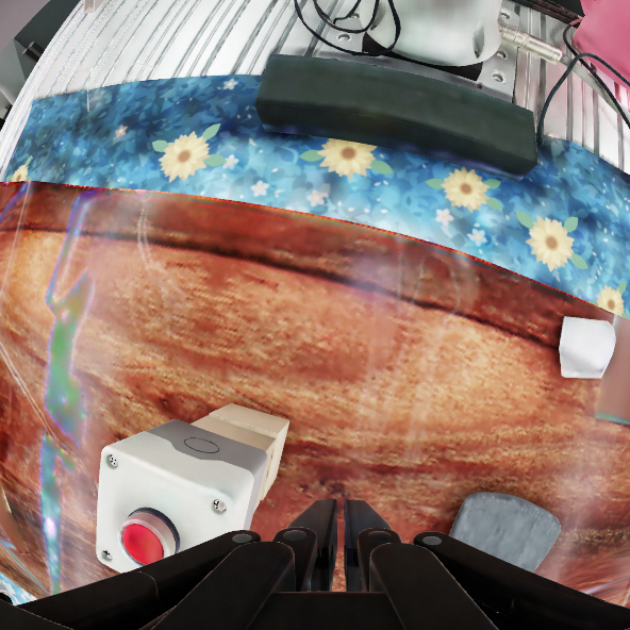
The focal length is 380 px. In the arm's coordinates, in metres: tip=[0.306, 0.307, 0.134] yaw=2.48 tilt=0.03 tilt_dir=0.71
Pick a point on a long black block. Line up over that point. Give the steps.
Long black block: pixel (374, 120)
Where the gripper would land: (346, 413)
Offset right in the picture ≈ 0.026 m
Offset up in the picture ≈ 0.268 m
Picture right, in the arm's axes = (cos(yaw), sin(yaw)) = (cos(2.48), sin(2.48)) = (-0.789, 0.614)
Picture up, in the arm's axes = (-sin(yaw), cos(yaw)) = (-0.614, -0.789)
Move = offset right × picture right + offset up × picture up = 0.026 × (-0.789, 0.614) + 0.268 × (-0.614, -0.789) = (-0.185, -0.195) m
Goal = tip + move = (0.306, 0.307) + (-0.185, -0.195) = (0.121, 0.112) m
Distance to move = √((-0.185)² + (-0.195)²) = 0.269 m
Lined up already (within 0.02 m)? 0.269 ≥ 0.02, so no
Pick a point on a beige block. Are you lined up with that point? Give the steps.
Beige block: pixel (232, 413)
Where the gripper would land: (346, 413)
Offset right in the picture ≈ -0.097 m
Offset up in the picture ≈ 0.006 m
Picture right, in the arm's axes = (cos(yaw), sin(yaw)) = (cos(2.48), sin(2.48)) = (-0.789, 0.614)
Picture up, in the arm's axes = (-sin(yaw), cos(yaw)) = (-0.614, -0.789)
Move = offset right × picture right + offset up × picture up = -0.097 × (-0.789, 0.614) + 0.006 × (-0.614, -0.789) = (0.073, -0.064) m
Goal = tip + move = (0.306, 0.307) + (0.073, -0.064) = (0.379, 0.243) m
Distance to move = √(0.073² + (-0.064)²) = 0.097 m
Lined up (within 0.02 m)? 0.097 ≥ 0.02, so no
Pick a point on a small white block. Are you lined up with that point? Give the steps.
Small white block: pixel (580, 338)
Where the gripper would land: (346, 413)
Offset right in the picture ≈ 0.237 m
Offset up in the picture ≈ 0.072 m
Picture right, in the arm's axes = (cos(yaw), sin(yaw)) = (cos(2.48), sin(2.48)) = (-0.789, 0.614)
Picture up, in the arm's axes = (-sin(yaw), cos(yaw)) = (-0.614, -0.789)
Move = offset right × picture right + offset up × picture up = 0.237 × (-0.789, 0.614) + 0.072 × (-0.614, -0.789) = (-0.231, 0.089) m
Goal = tip + move = (0.306, 0.307) + (-0.231, 0.089) = (0.075, 0.396) m
Distance to move = √((-0.231)² + 0.089²) = 0.248 m
Lined up (within 0.02 m)? 0.248 ≥ 0.02, so no
